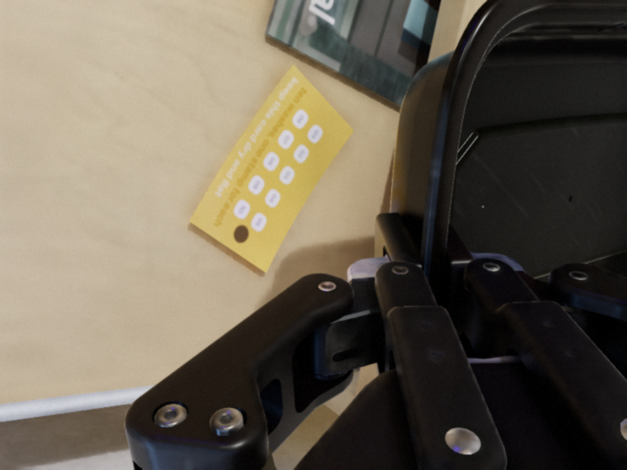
**I want the one farther from the camera, the spot at (560, 78) or the spot at (142, 335). Tell me briefly.**
Probably the spot at (142, 335).

**Quick one: depth of the spot at (99, 144), in mm? Tell me briefly.**
I'd estimate 213 mm.

**Guess how far the spot at (51, 179) is from the lens. Give it in mm. Tell me briefly.**
Roughly 205 mm from the viewpoint.

**Measure the spot at (158, 92) to the spot at (99, 144), straight line. Give it in mm. Tell me briefly.**
I'd say 33 mm.

**Can you tell how far the spot at (104, 270) is from the camera, in mm? Tell me briefly.**
226 mm or so.

**Camera distance of the spot at (43, 467), in mm? Tell me briefly.**
Roughly 348 mm from the viewpoint.

**From where this photo was taken, how far away is the spot at (158, 92), in mm? Tell me briefly.**
The depth is 223 mm.

